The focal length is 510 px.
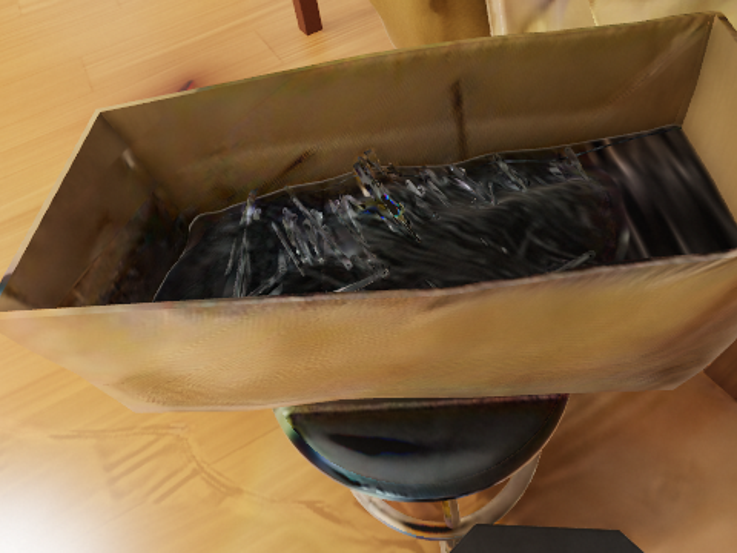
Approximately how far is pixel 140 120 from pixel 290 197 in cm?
12.1

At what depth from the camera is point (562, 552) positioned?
0.309 metres

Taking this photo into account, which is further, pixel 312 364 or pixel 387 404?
pixel 387 404

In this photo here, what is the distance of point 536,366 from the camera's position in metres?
0.325

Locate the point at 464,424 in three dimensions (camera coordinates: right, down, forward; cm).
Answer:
(7.9, 12.1, 41.5)

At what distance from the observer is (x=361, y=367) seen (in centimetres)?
30.5

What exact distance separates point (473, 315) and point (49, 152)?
1123 millimetres

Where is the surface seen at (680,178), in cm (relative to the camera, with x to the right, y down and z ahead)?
(21.9, -6.8, 35.4)

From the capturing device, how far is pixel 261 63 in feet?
3.830

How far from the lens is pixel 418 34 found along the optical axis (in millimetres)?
597

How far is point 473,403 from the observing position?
424 millimetres

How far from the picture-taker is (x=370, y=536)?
0.556m

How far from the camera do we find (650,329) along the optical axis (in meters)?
0.278

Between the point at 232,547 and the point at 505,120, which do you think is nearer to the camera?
the point at 505,120

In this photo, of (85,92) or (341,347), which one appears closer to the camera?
(341,347)

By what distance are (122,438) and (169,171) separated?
43.1cm

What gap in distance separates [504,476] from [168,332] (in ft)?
0.944

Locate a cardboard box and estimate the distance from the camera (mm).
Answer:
(109, 338), 277 mm
